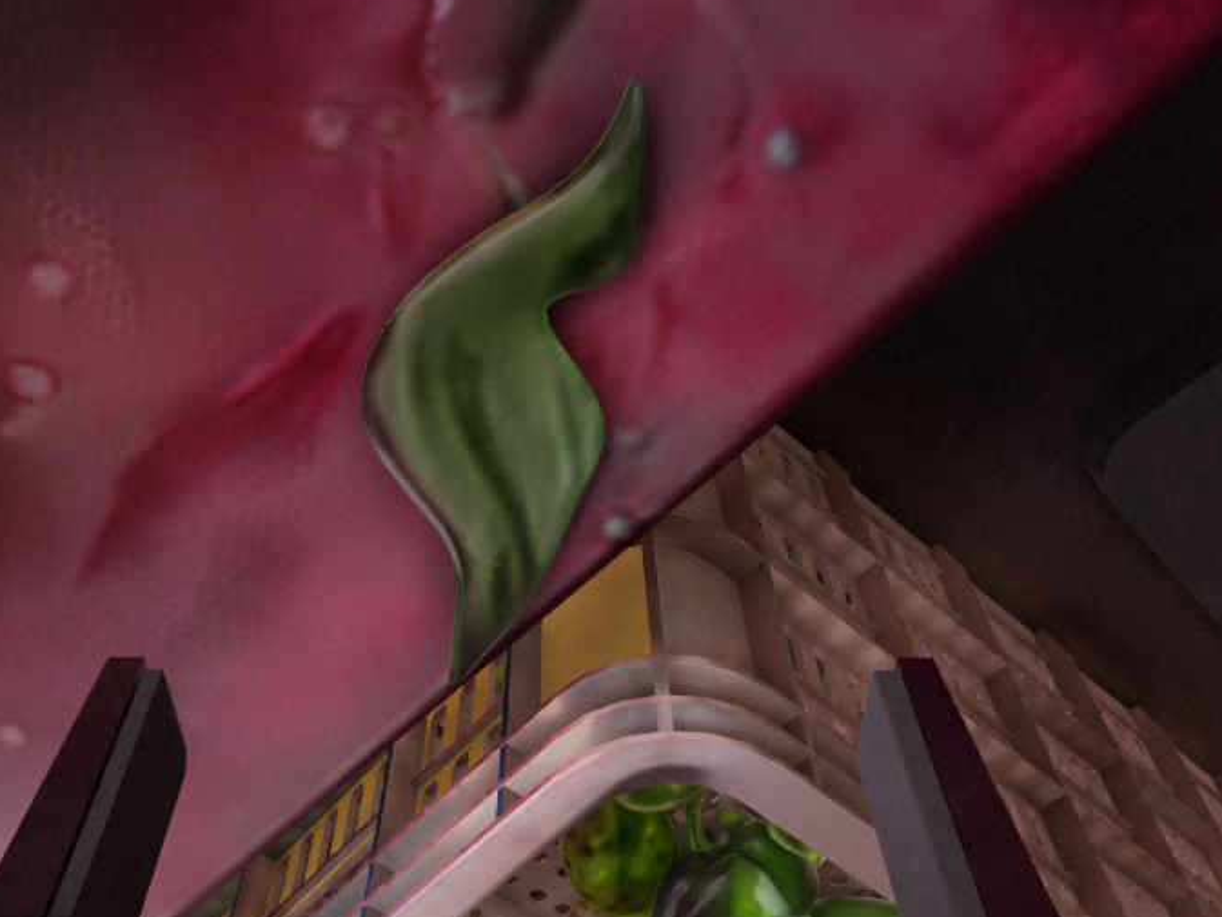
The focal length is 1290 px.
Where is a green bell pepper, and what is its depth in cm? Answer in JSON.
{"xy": [743, 892], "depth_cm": 67.2}
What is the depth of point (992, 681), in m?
0.543
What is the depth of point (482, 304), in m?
0.171
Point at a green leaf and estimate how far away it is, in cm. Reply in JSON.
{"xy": [514, 449], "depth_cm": 18.4}
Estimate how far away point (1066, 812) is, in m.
0.474
